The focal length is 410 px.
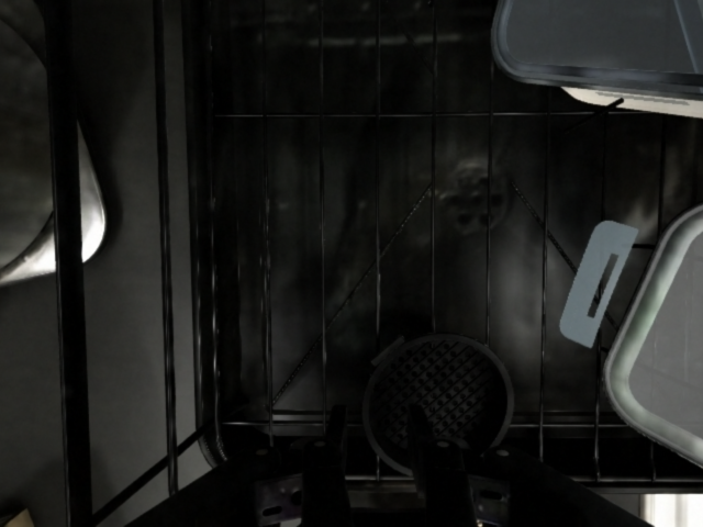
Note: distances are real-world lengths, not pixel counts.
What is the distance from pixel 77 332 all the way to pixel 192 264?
0.073 metres

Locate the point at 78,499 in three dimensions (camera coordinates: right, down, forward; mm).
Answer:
(-86, 75, 133)

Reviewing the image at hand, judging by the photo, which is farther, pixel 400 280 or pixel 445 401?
pixel 400 280

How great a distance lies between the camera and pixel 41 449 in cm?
26.2

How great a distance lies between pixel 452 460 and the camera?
129mm

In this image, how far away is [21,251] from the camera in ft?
0.755

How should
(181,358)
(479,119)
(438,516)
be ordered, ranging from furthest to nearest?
(181,358) > (479,119) > (438,516)

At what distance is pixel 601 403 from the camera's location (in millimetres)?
229

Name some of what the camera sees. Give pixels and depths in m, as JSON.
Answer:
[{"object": "filter cap", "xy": [376, 411], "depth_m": 0.202}]

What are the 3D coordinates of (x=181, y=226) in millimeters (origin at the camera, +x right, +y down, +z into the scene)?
(-101, -22, 250)

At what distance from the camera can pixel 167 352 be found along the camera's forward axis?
171 mm

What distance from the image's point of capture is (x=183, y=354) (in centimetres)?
25.5

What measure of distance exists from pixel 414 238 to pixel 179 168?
0.145m

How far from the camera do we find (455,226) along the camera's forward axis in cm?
23.0

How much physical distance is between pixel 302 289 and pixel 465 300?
0.093 meters

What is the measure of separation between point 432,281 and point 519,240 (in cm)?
6.6

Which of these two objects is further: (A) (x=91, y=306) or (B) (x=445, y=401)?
(A) (x=91, y=306)

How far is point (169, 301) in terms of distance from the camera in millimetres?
170
